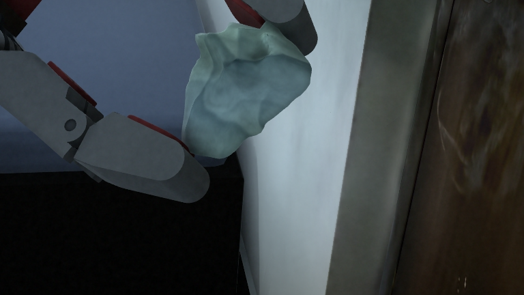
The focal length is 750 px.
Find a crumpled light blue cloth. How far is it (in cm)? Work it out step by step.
Position in the image: (226, 85)
Edges: (182, 126), (281, 33)
Apparent size = sqrt((281 - 182)**2 + (126 - 33)**2) = 136 px
Physical size ~ 6.2 cm
Distance = focal length * physical size / apparent size = 750 * 6.2 / 136 = 34.2 cm
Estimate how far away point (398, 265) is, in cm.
95.9
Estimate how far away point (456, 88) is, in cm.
78.2
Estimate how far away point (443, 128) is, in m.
0.82
